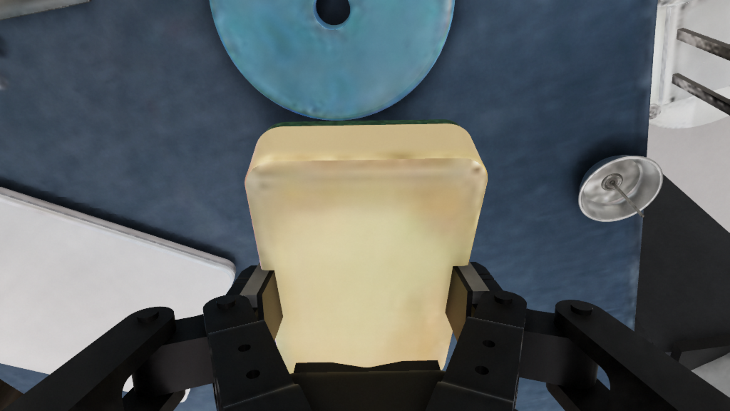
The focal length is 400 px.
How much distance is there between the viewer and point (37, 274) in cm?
28.6

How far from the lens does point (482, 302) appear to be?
0.354 feet

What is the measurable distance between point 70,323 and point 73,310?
0.019 metres

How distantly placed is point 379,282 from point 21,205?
25.1 cm

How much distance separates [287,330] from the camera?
0.493 ft

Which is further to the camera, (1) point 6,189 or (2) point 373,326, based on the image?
(1) point 6,189

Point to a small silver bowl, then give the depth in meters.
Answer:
[598, 200], 0.255 meters

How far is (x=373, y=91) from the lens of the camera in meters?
0.209

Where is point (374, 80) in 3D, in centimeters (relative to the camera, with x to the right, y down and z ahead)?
(0.5, -6.4, 20.6)

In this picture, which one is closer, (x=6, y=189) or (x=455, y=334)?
(x=455, y=334)

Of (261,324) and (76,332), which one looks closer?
(261,324)

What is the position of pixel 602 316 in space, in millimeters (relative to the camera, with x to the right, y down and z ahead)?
(60, 28, 100)

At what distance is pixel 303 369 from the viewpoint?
0.085 metres

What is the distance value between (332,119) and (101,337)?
15.5cm

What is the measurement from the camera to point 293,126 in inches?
4.94

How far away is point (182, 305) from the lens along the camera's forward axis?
304 mm

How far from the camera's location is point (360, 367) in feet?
0.279

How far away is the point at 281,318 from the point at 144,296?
0.208 meters
